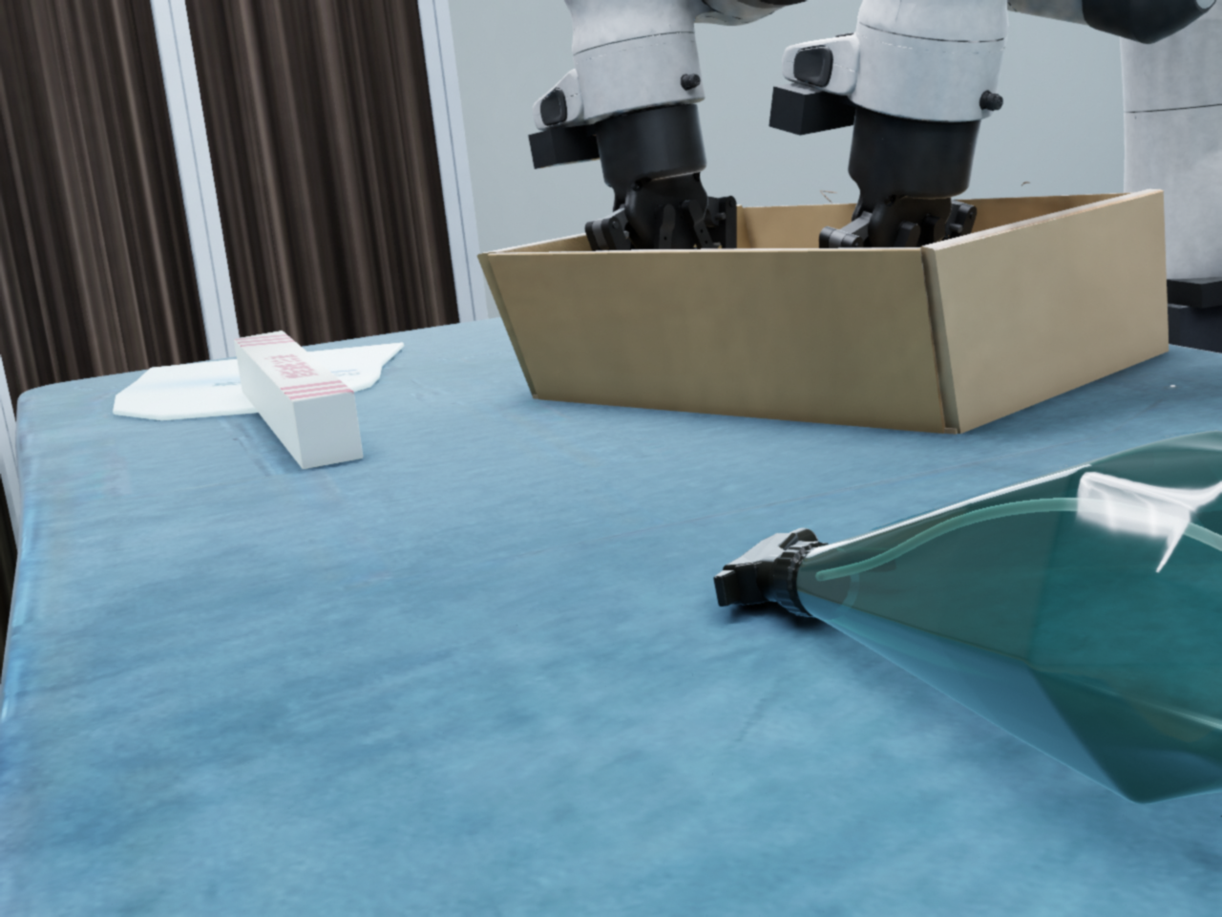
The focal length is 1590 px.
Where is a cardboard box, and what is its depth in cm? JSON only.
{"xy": [1028, 283], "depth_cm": 94.6}
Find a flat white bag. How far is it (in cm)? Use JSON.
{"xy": [197, 392], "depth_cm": 135.2}
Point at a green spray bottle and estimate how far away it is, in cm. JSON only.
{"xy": [1048, 651], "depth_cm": 42.6}
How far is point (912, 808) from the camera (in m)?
0.463
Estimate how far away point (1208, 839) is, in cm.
42.6
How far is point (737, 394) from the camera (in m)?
1.024
